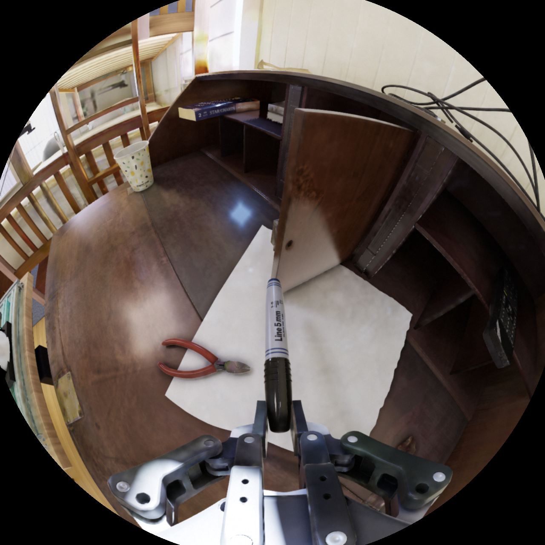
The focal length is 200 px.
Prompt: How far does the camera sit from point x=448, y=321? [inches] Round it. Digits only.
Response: 10

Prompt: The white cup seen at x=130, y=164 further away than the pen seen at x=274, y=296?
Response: Yes

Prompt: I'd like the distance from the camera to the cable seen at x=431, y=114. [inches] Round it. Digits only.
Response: 5

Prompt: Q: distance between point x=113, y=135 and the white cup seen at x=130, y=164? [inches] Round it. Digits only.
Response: 25

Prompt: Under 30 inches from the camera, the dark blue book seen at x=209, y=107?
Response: Yes

